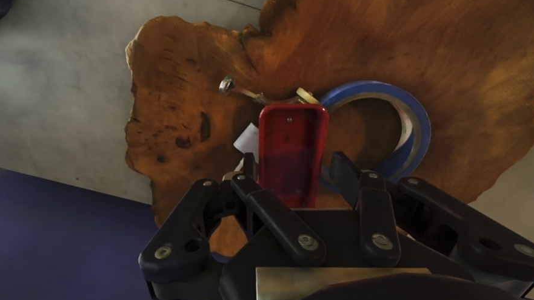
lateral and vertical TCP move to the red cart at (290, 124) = 1 mm left / 26 mm up.
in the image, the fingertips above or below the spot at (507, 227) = Above.
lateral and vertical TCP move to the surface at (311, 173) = 20 mm right / 15 mm down.
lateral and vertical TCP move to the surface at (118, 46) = 146 mm left / 82 mm up.
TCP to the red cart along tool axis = 12 mm.
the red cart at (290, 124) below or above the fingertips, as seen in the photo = Above.
